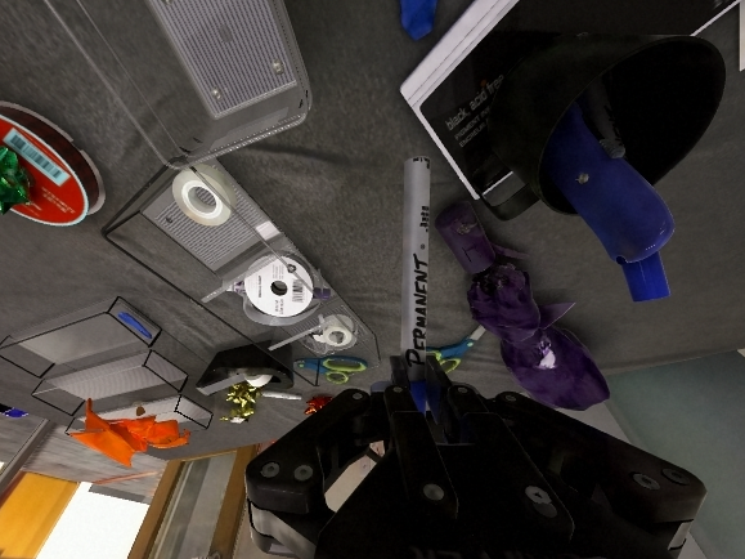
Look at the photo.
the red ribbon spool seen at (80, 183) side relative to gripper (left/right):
left
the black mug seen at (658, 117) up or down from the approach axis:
up
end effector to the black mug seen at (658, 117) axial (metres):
0.04
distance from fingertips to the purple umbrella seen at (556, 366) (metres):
0.34
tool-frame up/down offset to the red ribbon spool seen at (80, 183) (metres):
0.13 up
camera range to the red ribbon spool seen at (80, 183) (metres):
0.26
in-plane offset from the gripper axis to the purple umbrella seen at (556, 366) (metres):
0.25 right; 0.10 down
